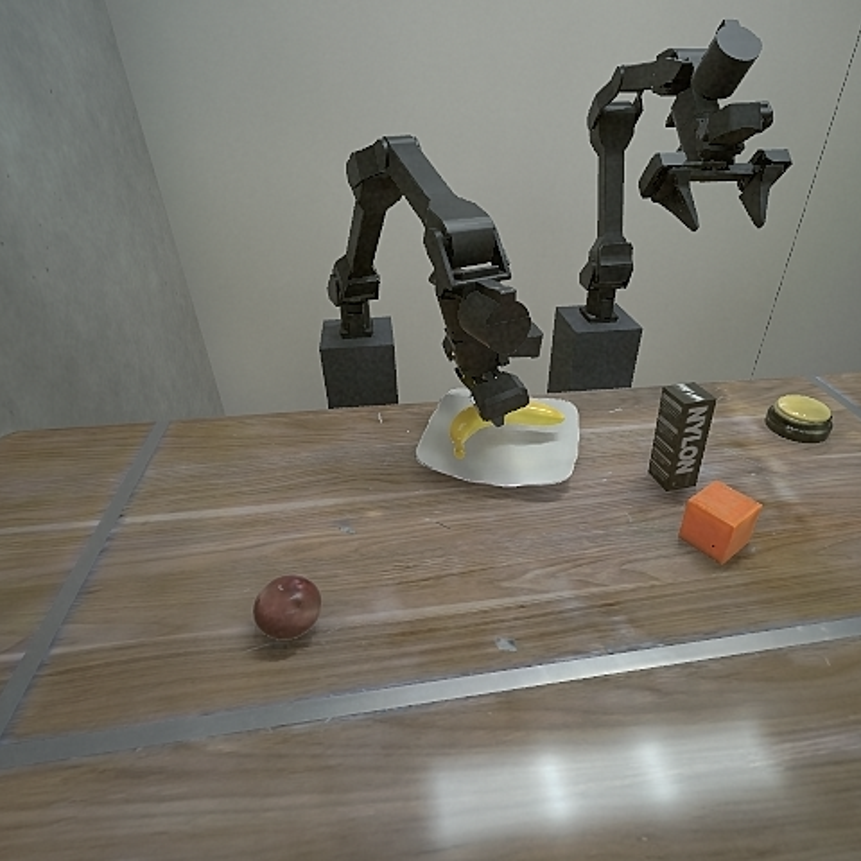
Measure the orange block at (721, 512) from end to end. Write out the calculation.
True size ≈ 7.7 cm
Edges: (701, 552), (734, 489)
Size in the image = sqrt((734 - 701)^2 + (552 - 489)^2) = 71 px
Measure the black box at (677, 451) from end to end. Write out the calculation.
True size ≈ 13.8 cm
Edges: (670, 491), (691, 382)
Size in the image = sqrt((691 - 670)^2 + (491 - 382)^2) = 111 px
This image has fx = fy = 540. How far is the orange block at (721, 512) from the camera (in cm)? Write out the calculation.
Distance from the camera = focal length * true size / size in the image = 540 * 7.7 / 71 = 58.6 cm
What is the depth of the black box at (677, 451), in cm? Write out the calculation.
Distance from the camera = focal length * true size / size in the image = 540 * 13.8 / 111 = 67.1 cm
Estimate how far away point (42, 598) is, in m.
0.542
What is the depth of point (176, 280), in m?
1.483
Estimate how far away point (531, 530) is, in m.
0.622
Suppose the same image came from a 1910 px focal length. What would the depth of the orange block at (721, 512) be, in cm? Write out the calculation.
Distance from the camera = focal length * true size / size in the image = 1910 * 7.7 / 71 = 207.1 cm
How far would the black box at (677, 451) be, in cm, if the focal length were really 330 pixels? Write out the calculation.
Distance from the camera = focal length * true size / size in the image = 330 * 13.8 / 111 = 41.0 cm
